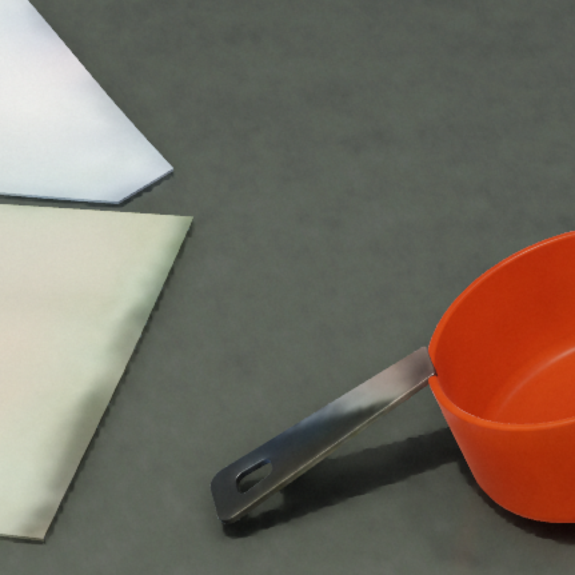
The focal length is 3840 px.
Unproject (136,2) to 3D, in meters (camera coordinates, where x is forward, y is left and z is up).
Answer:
(1.110, 0.044, 0.082)

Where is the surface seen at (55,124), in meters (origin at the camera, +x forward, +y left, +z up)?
(1.062, 0.064, 0.045)

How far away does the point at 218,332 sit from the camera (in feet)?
3.228

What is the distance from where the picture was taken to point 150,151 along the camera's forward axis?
104.7 cm

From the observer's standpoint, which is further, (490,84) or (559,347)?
(490,84)

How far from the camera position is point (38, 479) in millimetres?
943

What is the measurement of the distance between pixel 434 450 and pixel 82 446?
8.8cm

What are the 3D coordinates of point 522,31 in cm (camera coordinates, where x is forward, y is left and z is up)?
(107.4, -6.6, 7.1)

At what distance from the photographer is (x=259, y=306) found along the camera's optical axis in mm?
991

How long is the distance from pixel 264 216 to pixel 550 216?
3.00 inches

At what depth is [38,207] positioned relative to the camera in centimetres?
103.3

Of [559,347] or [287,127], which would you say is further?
[287,127]

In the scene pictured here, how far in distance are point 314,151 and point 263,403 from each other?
106 millimetres

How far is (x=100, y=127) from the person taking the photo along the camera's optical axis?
1.058 meters

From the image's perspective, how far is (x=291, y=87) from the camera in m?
1.067

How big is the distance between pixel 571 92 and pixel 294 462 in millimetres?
180

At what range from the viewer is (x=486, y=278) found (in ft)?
3.048

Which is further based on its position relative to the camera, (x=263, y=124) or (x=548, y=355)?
(x=263, y=124)

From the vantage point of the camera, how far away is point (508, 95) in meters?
1.051

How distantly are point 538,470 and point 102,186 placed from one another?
197mm

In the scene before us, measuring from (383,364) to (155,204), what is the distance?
9.8 cm
